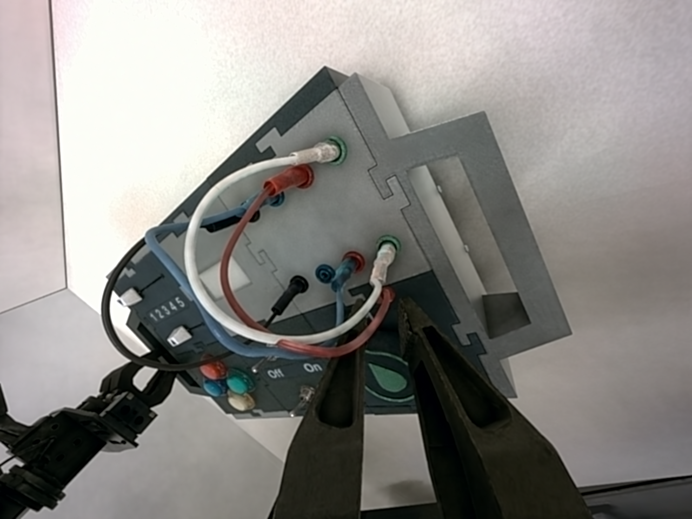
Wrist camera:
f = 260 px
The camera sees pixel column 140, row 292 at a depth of 25.3 centimetres.
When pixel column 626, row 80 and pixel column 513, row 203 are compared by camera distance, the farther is pixel column 626, row 80.
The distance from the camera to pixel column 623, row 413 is 23.4 centimetres.
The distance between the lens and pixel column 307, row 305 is 18.2 centimetres.
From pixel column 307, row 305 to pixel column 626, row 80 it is 22.9 centimetres.
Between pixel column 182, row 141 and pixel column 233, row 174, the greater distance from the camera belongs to pixel column 182, row 141.
